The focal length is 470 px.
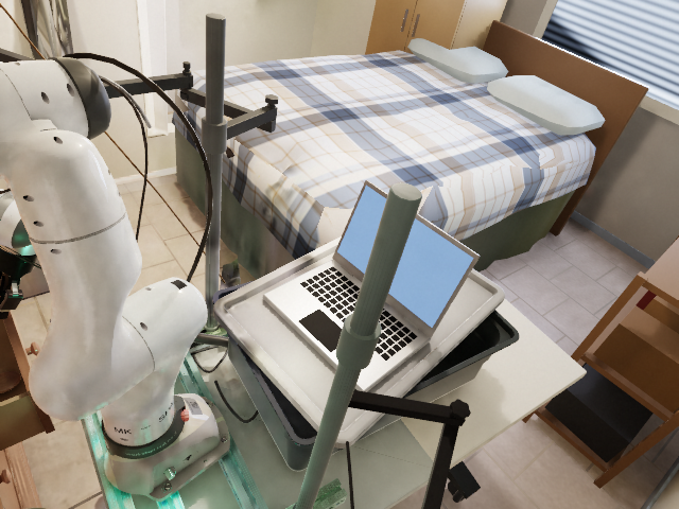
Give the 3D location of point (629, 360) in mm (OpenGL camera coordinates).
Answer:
(1023, -372, -1666)

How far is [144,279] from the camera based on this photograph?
225.2cm

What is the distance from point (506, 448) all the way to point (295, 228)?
1.251 metres

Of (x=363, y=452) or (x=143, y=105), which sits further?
(x=143, y=105)

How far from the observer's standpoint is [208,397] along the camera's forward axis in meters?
1.010

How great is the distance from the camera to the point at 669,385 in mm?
1593

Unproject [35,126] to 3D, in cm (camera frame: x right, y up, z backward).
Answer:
(-34.2, 14.4, -53.2)

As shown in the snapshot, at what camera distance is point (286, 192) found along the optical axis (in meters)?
1.884

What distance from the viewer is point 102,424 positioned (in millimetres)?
776

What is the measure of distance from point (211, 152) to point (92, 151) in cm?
30.2

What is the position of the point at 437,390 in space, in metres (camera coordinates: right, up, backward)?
(0.223, -0.310, -1.076)

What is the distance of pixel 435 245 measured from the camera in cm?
96.0

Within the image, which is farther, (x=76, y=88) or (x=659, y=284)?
(x=659, y=284)

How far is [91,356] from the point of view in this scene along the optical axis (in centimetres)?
58.3

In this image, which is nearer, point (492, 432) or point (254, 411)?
point (254, 411)

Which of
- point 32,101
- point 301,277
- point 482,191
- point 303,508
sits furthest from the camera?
point 482,191

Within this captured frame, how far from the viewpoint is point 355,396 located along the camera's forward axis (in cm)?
62.5

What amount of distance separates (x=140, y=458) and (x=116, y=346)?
0.292 metres

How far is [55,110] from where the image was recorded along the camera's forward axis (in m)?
0.552

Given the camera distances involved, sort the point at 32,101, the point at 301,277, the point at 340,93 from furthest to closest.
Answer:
the point at 340,93 → the point at 301,277 → the point at 32,101

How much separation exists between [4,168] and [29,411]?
696mm

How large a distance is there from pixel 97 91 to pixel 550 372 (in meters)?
1.241

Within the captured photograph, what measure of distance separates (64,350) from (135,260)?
13.6 cm
